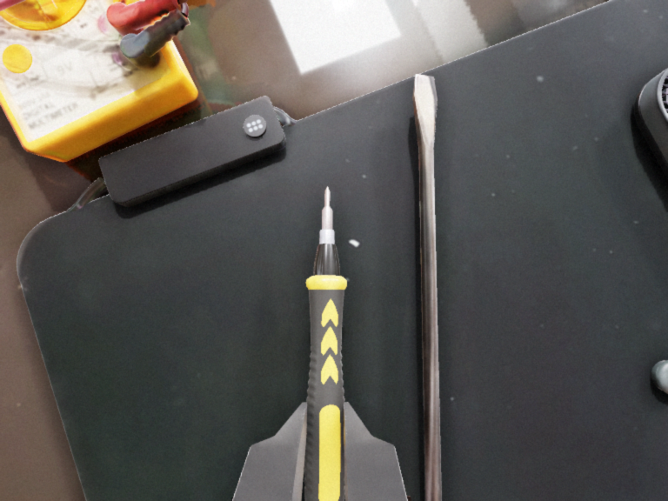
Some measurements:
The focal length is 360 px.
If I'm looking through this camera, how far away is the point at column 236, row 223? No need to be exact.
roughly 16 cm
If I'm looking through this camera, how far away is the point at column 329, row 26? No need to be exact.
roughly 17 cm
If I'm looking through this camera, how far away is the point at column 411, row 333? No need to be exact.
roughly 15 cm
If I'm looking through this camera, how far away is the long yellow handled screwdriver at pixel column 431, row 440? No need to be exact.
roughly 13 cm
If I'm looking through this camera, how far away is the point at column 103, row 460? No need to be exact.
roughly 14 cm
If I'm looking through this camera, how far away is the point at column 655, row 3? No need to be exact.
roughly 17 cm
